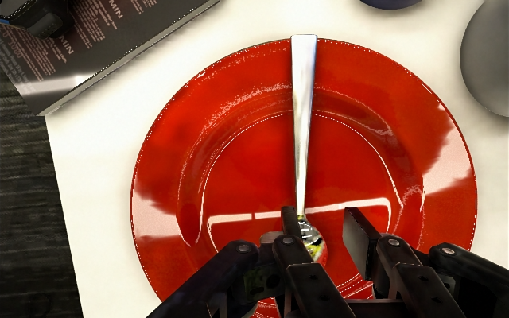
measured fingertip distance to the metal spoon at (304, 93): 89 millimeters
fingertip offset to the point at (63, 27): 169 millimeters left / 114 millimeters up / 60 millimeters forward
jaw tip to the point at (372, 62) distance: 117 millimeters
remaining TCP advance to the point at (29, 84): 66 millimeters
required lateral move for the point at (29, 84): Left
